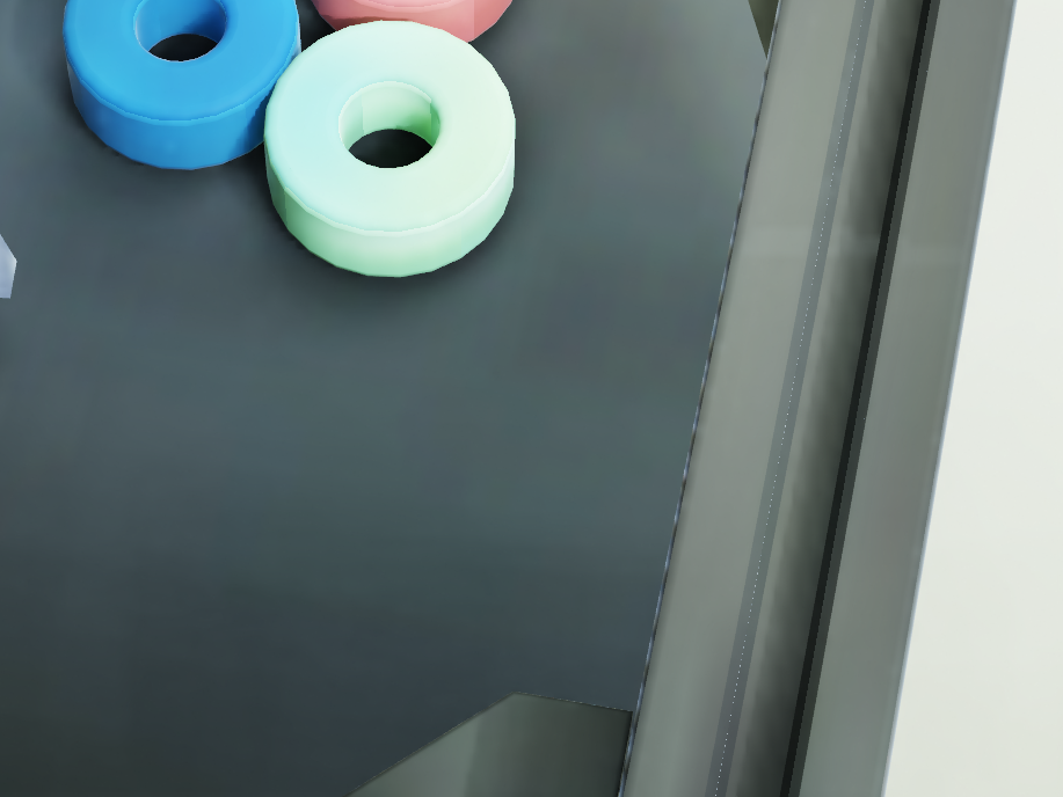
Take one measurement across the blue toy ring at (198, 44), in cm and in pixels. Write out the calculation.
Physical span: about 3.5 cm
Edge pixels: (67, 67), (299, 28)
Apparent span = sqrt((299 - 67)^2 + (67 - 28)^2) = 235 px
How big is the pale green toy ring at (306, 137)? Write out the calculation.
Physical span: about 3.9 cm
Edge pixels: (388, 20), (388, 276)
Apparent span = 276 - 20 = 256 px
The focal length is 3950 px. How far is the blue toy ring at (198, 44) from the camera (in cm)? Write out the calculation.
Depth = focal length * physical span / apparent span = 3950 * 3.5 / 235 = 58.8 cm
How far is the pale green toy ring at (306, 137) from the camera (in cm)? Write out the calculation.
Depth = focal length * physical span / apparent span = 3950 * 3.9 / 256 = 60.2 cm
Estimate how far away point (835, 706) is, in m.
0.305
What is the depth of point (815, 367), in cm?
32.6
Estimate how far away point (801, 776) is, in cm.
30.2
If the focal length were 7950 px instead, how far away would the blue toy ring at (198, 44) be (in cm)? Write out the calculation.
Depth = focal length * physical span / apparent span = 7950 * 3.5 / 235 = 118.4 cm
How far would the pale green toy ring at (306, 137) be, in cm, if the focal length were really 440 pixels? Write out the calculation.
Depth = focal length * physical span / apparent span = 440 * 3.9 / 256 = 6.7 cm
